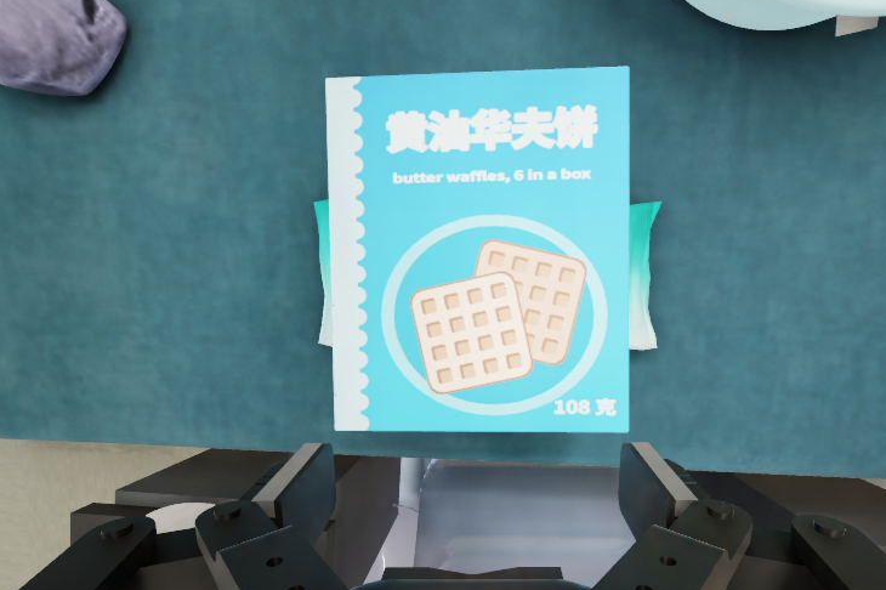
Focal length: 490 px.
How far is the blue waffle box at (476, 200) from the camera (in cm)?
22.1
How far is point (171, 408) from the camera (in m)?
0.333
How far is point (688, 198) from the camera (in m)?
0.315
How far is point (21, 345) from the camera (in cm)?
33.1
